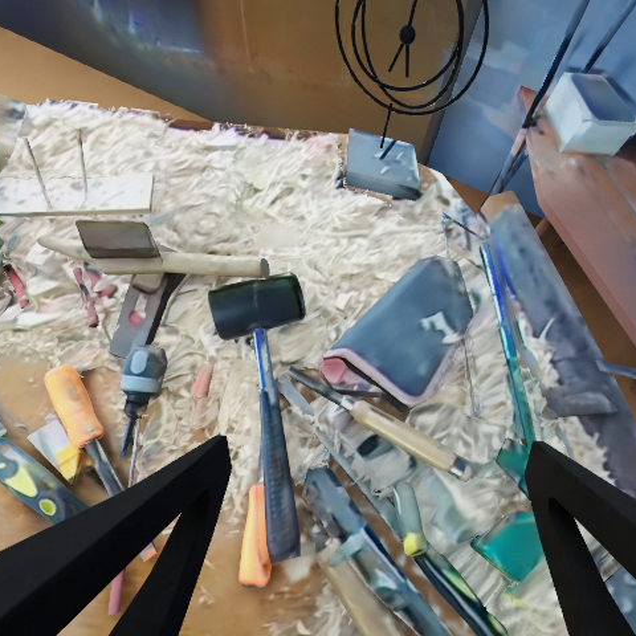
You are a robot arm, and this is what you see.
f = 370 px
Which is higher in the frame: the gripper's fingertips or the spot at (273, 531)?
The gripper's fingertips.
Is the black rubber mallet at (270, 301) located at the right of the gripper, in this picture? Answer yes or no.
No.
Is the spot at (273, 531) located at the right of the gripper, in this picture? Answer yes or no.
No.
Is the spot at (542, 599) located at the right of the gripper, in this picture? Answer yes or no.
Yes.
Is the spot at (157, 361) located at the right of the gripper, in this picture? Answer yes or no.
No.
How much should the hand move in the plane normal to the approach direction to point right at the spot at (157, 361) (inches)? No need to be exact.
9 inches to the left; 4 inches down.
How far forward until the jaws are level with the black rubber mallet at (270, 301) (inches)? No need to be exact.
11 inches.
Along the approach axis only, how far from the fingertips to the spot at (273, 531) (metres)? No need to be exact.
0.12 metres.
